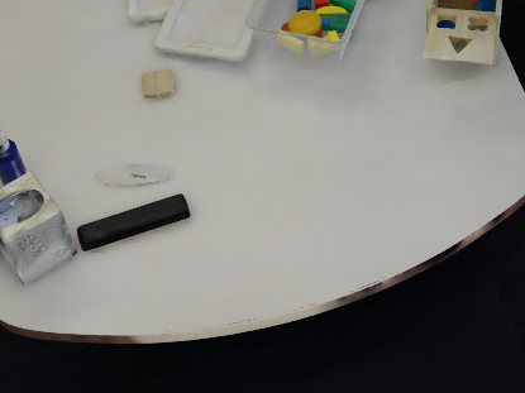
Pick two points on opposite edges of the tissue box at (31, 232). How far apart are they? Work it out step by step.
Real size ≈ 17.2 cm
Edges: (3, 185), (53, 267)
Size in the image = √((53 − 3)² + (267 − 185)²) = 96 px
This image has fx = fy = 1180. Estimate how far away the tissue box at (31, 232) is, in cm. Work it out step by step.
Depth = focal length × real size / size in the image = 1180 × 17.2 / 96 = 211.4 cm
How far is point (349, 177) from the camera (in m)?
2.188
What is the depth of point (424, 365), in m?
2.770
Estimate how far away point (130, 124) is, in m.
2.298
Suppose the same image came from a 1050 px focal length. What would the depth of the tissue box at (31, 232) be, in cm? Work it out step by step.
Depth = focal length × real size / size in the image = 1050 × 17.2 / 96 = 188.1 cm
